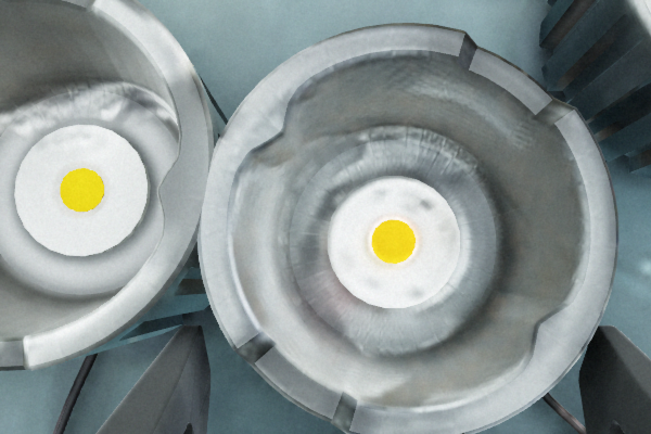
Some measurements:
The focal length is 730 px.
(1) Q: how far are the fingertips from the black finned heatsink at pixel <454, 168> (mm)?
Solution: about 39 mm
(2) Does point <524, 126> sit on the left-hand side of the gripper in this picture? Reply YES or NO.
Solution: NO
(3) How far does point <549, 15> sit to either side of the jaws (mm)?
Solution: 35 mm right
